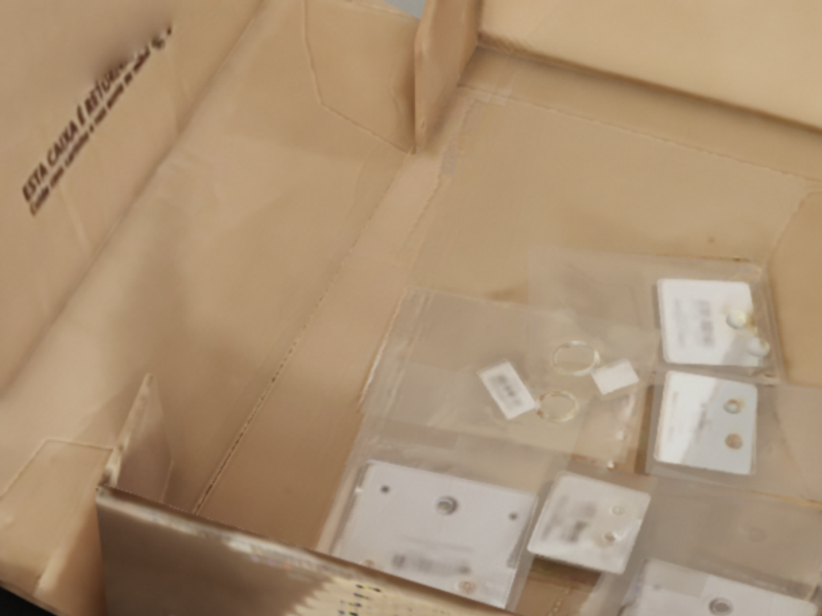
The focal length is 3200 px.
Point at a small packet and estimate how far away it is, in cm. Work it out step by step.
Position in the image: (584, 507)
Edge pixels: (532, 502), (719, 549)
Size in the image = √((719 - 532)² + (549 - 502)²) = 193 px
Real size ≈ 5.9 cm
Depth = focal length · real size / size in the image = 3200 · 5.9 / 193 = 97.8 cm
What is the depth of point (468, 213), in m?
1.079
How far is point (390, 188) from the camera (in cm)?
108.6
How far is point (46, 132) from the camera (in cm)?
99.2
